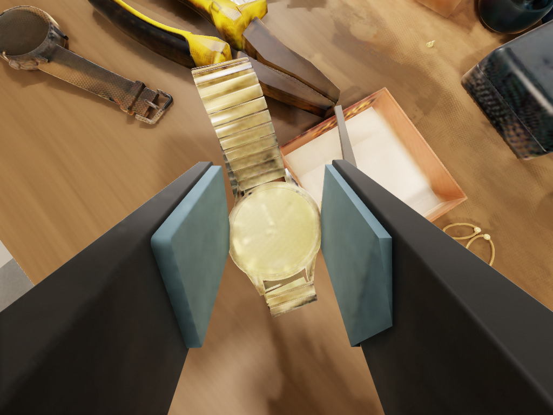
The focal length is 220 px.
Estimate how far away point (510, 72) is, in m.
0.142
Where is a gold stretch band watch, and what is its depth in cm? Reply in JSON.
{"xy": [263, 229], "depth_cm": 7.4}
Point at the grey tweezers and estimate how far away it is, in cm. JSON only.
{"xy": [341, 126], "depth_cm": 13.7}
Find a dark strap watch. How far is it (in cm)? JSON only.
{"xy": [27, 31], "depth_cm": 15.2}
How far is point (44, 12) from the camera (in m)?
0.155
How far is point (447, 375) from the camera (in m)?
0.023
